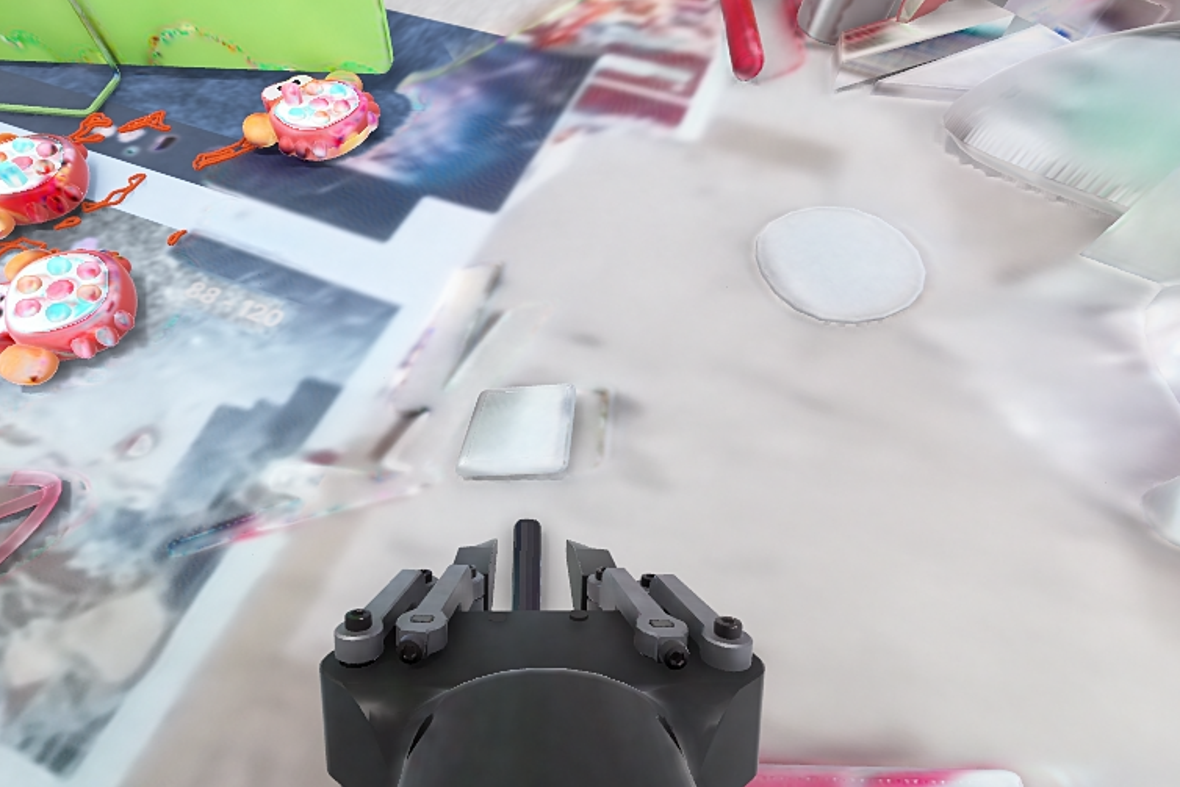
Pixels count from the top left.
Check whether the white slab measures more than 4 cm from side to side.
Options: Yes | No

Yes

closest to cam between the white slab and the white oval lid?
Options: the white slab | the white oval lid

the white slab

